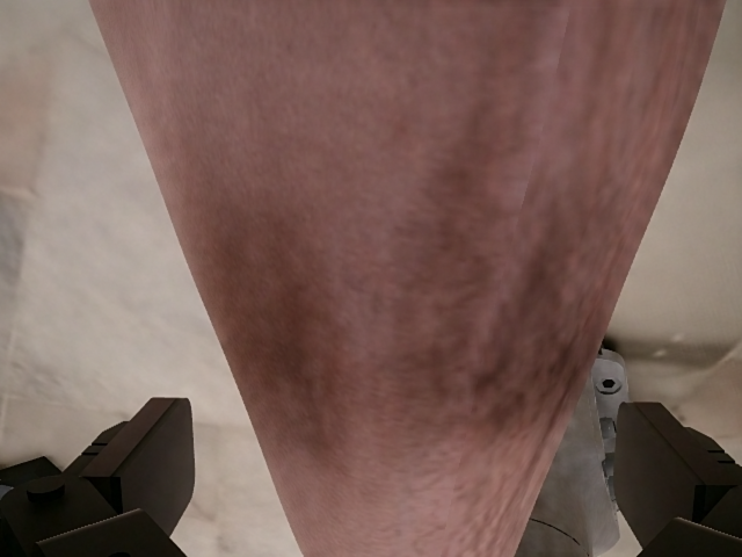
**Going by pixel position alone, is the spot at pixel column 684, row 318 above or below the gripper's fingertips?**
Above

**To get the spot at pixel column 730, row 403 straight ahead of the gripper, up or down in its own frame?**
down

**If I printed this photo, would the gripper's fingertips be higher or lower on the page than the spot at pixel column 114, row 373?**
Lower

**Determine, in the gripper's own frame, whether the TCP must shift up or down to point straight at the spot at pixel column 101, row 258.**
down

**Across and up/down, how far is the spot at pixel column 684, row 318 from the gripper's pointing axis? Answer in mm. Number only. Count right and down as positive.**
189, 58

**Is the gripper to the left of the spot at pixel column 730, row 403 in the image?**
Yes

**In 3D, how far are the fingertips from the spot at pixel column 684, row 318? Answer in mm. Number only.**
383

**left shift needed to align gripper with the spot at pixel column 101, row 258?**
Yes

